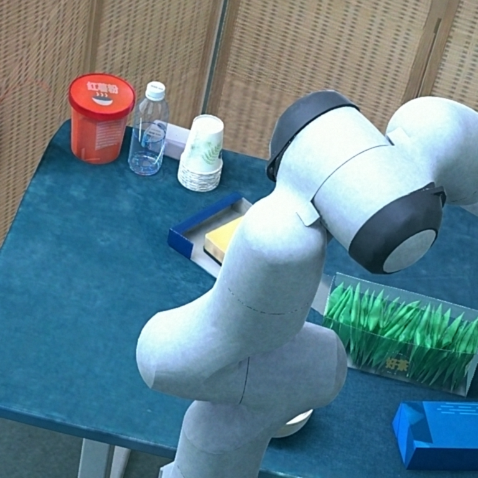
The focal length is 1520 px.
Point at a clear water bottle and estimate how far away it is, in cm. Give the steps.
Position in the image: (152, 144)
Edge pixels: (131, 133), (164, 138)
Apparent size = sqrt((164 - 131)**2 + (138 - 133)**2) = 33 px
Physical size ~ 5.7 cm
Depth = focal length * physical size / apparent size = 1520 * 5.7 / 33 = 262.5 cm
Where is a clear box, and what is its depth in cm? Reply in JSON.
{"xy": [436, 365], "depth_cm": 231.5}
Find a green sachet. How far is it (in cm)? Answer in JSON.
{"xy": [423, 327], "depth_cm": 231.8}
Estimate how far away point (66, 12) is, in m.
2.790
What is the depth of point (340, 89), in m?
3.294
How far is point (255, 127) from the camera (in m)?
3.444
